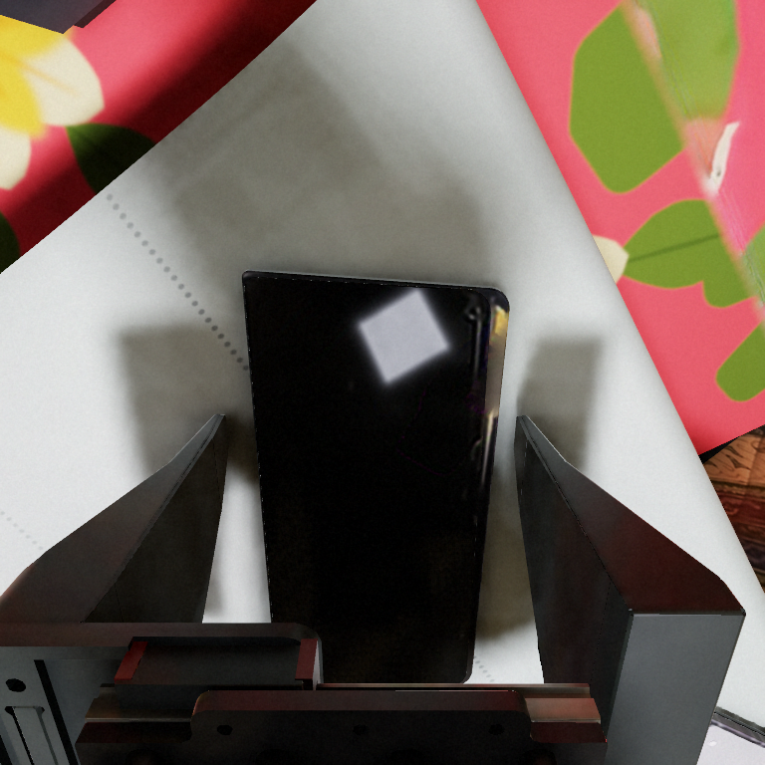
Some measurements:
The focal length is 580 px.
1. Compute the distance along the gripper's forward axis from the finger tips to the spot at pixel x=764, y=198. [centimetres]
20.0 centimetres
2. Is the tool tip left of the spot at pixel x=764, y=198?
yes
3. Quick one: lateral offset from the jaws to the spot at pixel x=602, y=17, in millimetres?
right by 112 millimetres
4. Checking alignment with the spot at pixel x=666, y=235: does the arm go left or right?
right
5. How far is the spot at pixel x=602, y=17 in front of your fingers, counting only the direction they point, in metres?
0.183 metres
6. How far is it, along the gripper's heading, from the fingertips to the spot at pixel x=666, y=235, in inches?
7.9 inches
